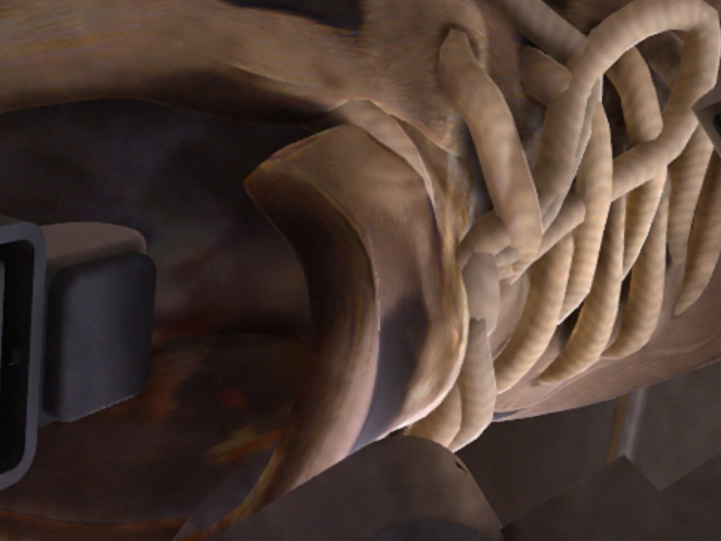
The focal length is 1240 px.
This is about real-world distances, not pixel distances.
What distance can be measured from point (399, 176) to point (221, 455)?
0.259ft

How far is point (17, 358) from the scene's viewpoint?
147mm

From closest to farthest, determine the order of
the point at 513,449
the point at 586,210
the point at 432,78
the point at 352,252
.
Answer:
the point at 352,252, the point at 432,78, the point at 586,210, the point at 513,449

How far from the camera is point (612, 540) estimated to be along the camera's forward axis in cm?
6.1

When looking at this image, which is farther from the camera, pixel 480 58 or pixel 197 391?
pixel 197 391

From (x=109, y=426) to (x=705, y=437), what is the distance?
22.8 cm

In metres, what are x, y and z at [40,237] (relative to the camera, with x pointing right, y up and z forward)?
(-0.037, 0.004, 0.145)

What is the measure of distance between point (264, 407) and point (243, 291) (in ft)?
0.11

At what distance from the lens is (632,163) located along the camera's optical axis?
19.8 centimetres

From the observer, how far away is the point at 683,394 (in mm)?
402

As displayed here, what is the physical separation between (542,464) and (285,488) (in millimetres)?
345

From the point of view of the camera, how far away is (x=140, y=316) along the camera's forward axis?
16.1cm

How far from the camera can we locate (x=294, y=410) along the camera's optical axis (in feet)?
0.50

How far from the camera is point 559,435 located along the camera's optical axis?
475 millimetres

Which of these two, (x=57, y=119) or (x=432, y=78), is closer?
(x=432, y=78)

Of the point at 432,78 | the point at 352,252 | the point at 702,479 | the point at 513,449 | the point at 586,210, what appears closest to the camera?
the point at 702,479

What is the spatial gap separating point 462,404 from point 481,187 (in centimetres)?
3.2

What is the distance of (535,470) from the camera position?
49.3 centimetres

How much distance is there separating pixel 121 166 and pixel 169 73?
0.292 feet

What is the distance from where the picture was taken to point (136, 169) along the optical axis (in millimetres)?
241

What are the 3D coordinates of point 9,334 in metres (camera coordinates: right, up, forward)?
(-0.041, -0.008, 0.147)

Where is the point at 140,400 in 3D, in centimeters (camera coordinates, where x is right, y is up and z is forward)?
(-4.2, -2.5, 23.6)

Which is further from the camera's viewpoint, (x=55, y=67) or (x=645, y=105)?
(x=645, y=105)
